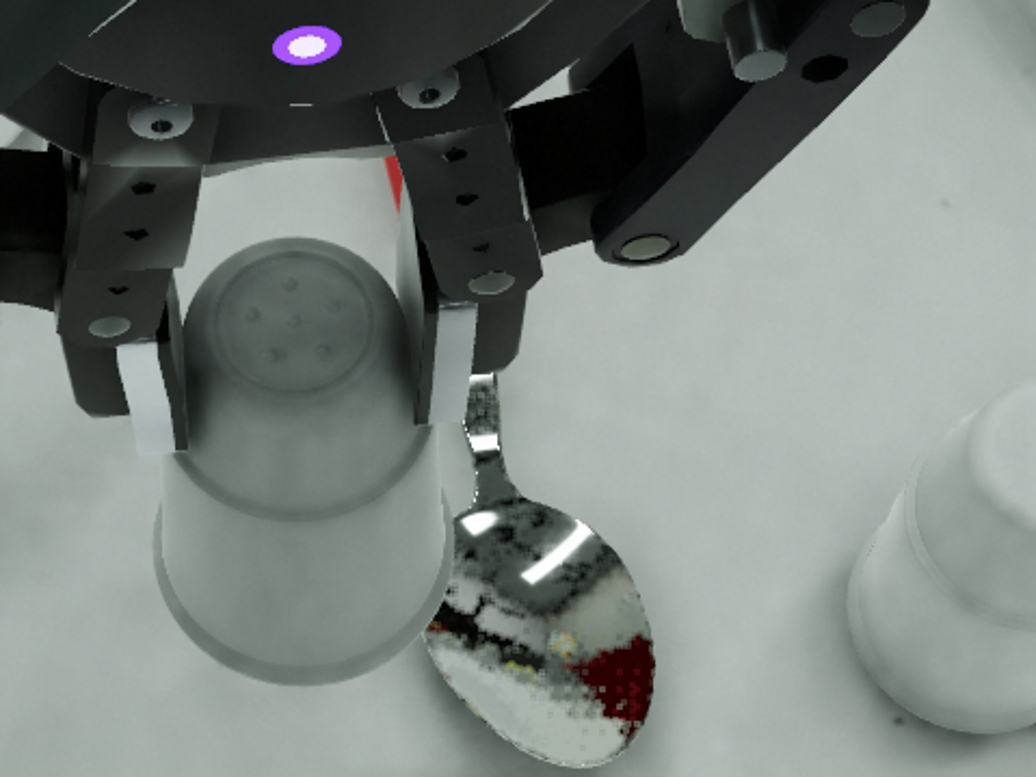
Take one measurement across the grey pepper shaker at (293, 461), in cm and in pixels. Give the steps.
Physical size ≈ 3.7 cm
Endpoints: (160, 461), (438, 461)
Size in the image = 438 - 160 = 278 px
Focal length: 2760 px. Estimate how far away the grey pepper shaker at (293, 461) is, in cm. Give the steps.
Distance = focal length * physical size / size in the image = 2760 * 3.7 / 278 = 36.7 cm
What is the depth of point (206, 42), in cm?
22.6
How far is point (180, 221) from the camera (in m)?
0.293
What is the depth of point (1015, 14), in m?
0.529
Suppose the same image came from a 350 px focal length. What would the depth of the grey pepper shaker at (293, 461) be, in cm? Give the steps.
Distance = focal length * physical size / size in the image = 350 * 3.7 / 278 = 4.7 cm
